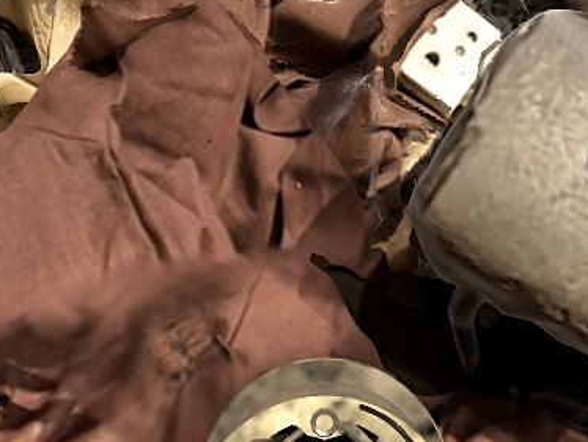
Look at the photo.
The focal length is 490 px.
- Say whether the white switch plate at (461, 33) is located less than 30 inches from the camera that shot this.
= yep
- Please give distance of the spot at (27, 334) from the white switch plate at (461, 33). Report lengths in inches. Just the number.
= 10.8
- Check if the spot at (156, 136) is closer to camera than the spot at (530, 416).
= nope
